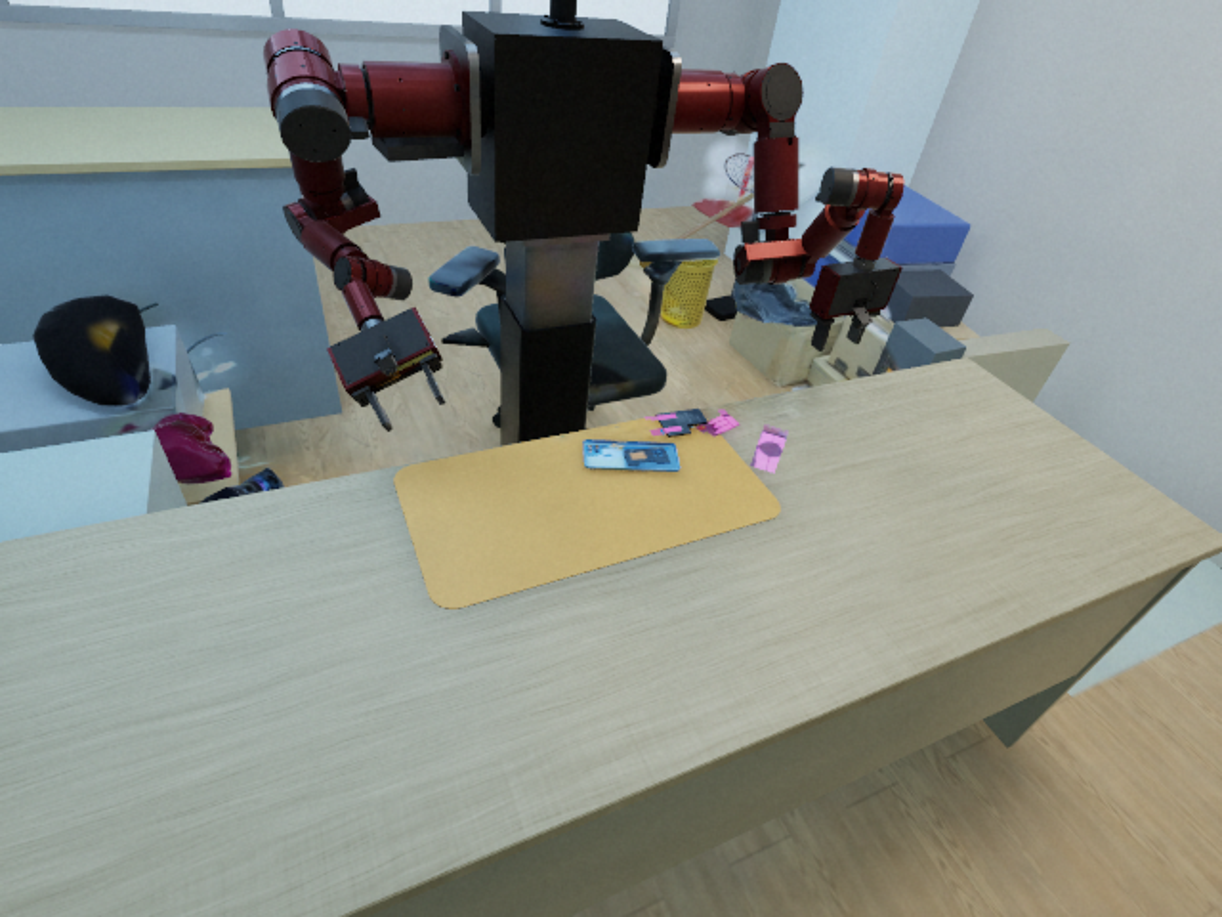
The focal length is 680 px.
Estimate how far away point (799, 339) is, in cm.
264.7
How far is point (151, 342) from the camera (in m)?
1.586
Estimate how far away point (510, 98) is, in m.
1.050
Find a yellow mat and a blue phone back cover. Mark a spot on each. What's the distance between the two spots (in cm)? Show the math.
Yellow mat: at (487, 532), depth ~ 99.7 cm
Blue phone back cover: at (611, 457), depth ~ 114.9 cm
Gap across the image ~ 21.4 cm
Depth gap = 114.9 - 99.7 = 15.2 cm
Total distance = sqrt(gap across the image**2 + depth gap**2) = sqrt(21.4**2 + 15.2**2) = 26.2 cm
